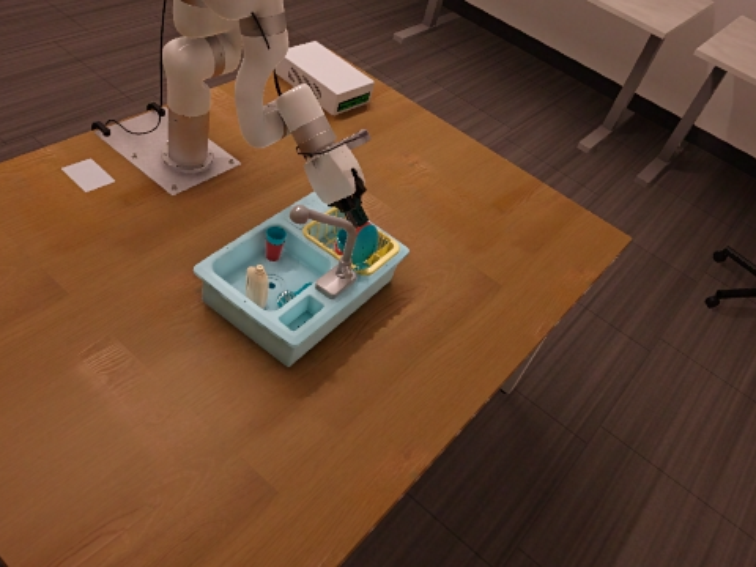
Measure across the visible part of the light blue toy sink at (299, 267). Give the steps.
Real size ≈ 27.0 cm
Edge pixels: (261, 223), (343, 319)
Apparent size = √((343 - 261)² + (319 - 223)²) = 126 px
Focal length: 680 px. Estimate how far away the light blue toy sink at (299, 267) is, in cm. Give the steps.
Depth = focal length · real size / apparent size = 680 · 27.0 / 126 = 145.7 cm
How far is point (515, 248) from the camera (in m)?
1.732
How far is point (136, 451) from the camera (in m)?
1.132
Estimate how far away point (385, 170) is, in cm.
184.2
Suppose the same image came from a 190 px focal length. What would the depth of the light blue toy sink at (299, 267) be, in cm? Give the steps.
Depth = focal length · real size / apparent size = 190 · 27.0 / 126 = 40.7 cm
